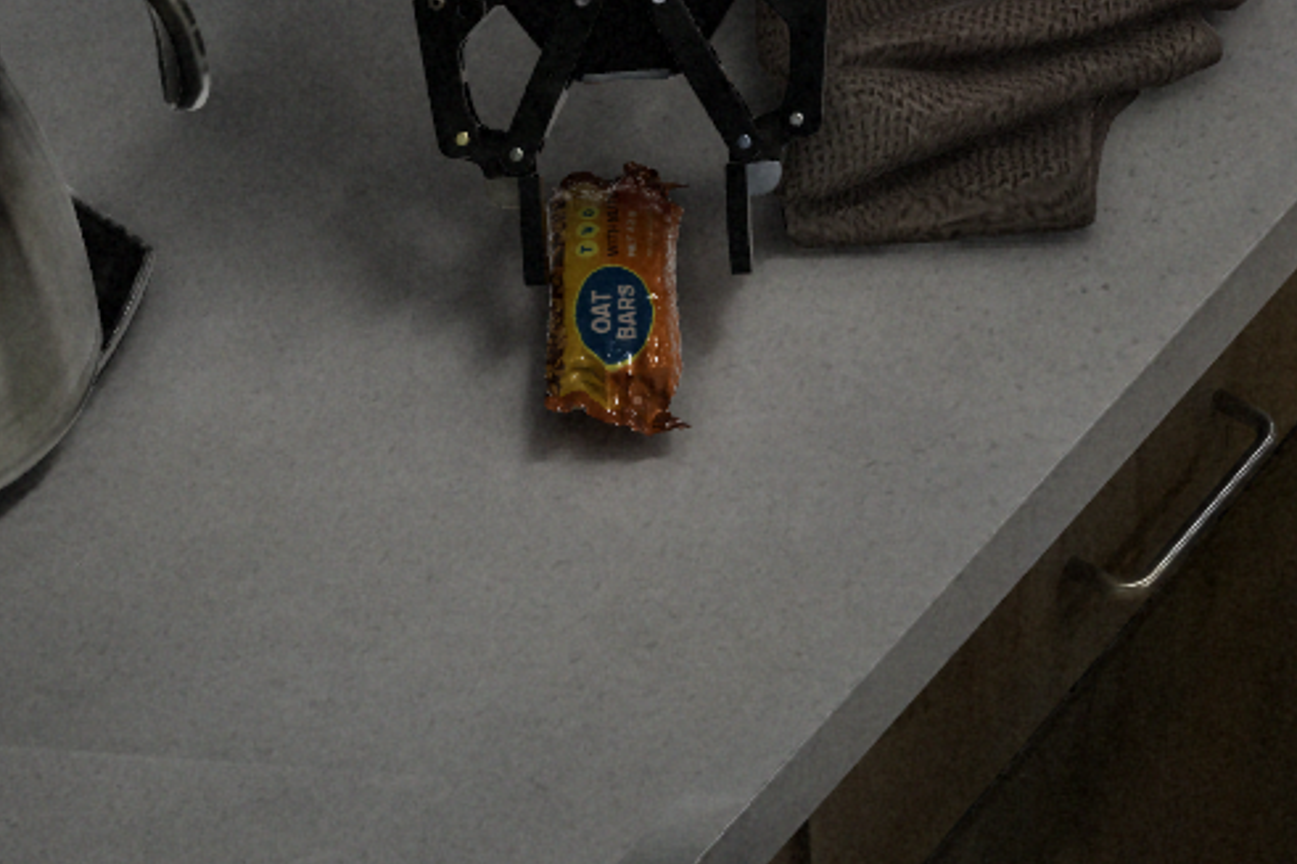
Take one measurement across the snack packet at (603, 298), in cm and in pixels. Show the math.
Real size ≈ 4.3 cm
Opposite edges: (549, 299), (675, 298)
Size in pixels = √((675 - 549)² + (299 - 298)²) = 126 px
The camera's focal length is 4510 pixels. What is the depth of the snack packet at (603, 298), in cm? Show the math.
Depth = focal length × real size / size in pixels = 4510 × 4.3 / 126 = 153.9 cm
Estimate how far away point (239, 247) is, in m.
1.593
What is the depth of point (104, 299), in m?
1.558
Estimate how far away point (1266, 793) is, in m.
1.904
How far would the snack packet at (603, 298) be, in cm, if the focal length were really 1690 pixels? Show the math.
Depth = focal length × real size / size in pixels = 1690 × 4.3 / 126 = 57.7 cm
